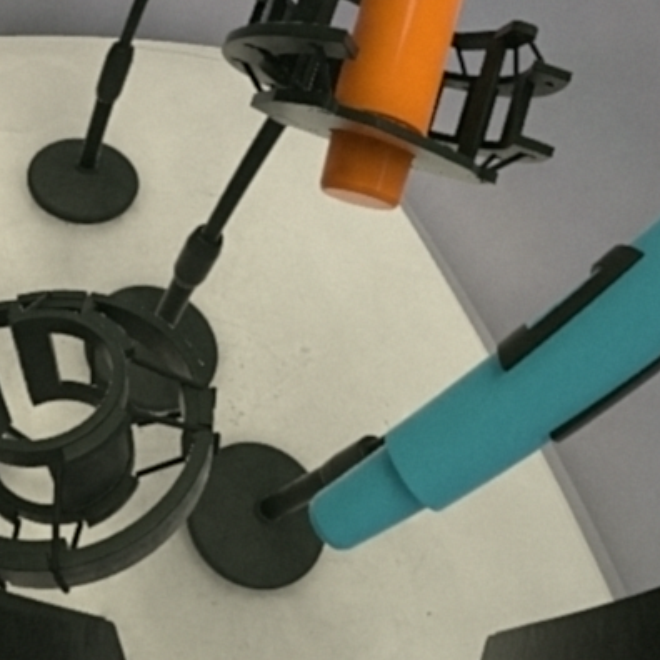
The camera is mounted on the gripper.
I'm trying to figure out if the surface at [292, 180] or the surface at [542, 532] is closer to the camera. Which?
the surface at [542, 532]
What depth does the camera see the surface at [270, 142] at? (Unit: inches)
9.2 inches
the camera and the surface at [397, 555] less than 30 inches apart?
yes
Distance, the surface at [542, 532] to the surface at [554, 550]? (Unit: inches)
1.1 inches
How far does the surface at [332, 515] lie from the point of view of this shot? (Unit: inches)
6.0 inches
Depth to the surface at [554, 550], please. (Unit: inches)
20.3 inches
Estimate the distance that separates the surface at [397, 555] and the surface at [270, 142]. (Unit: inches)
13.6 inches
